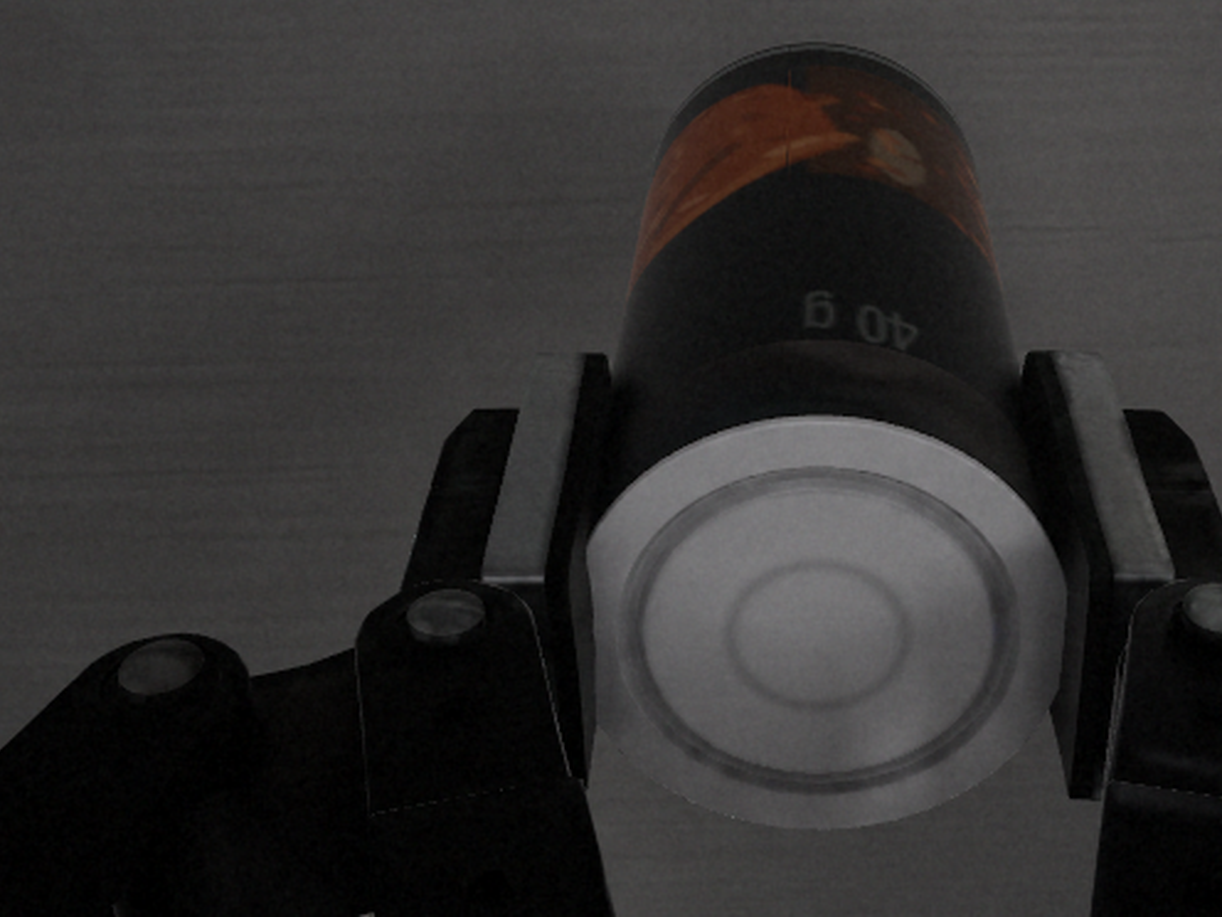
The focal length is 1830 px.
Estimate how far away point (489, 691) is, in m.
0.120
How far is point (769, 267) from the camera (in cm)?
16.2
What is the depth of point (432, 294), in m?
0.297
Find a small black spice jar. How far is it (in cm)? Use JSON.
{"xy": [804, 235], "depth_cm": 16.7}
